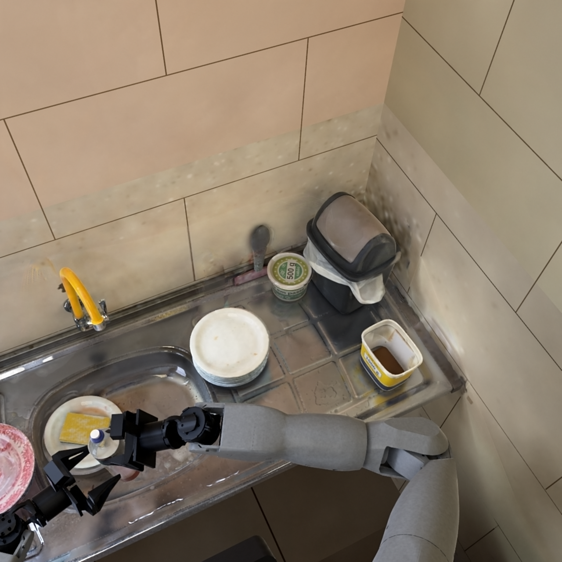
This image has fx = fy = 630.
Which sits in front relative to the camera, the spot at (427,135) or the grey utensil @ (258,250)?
It's the spot at (427,135).

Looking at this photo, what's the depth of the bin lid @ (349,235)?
It's 5.1 feet away.

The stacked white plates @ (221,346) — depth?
The stacked white plates @ (221,346) sits about 5.2 feet away.

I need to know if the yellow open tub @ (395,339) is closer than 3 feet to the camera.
No

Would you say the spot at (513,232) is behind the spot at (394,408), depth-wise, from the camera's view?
No

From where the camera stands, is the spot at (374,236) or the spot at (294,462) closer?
The nearer one is the spot at (294,462).

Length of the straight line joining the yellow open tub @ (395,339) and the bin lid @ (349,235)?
Straight line: 1.0 feet.

